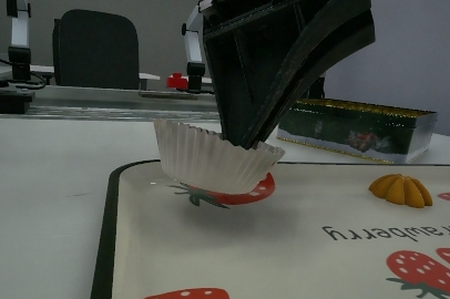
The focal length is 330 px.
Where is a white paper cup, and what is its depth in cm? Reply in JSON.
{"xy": [218, 161], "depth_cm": 16.1}
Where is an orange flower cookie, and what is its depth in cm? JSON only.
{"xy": [399, 192], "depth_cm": 24.7}
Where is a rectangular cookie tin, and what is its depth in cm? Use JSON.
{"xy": [358, 129], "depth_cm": 40.2}
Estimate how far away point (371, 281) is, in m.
0.15
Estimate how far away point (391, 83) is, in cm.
82.5
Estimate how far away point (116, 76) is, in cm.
202.5
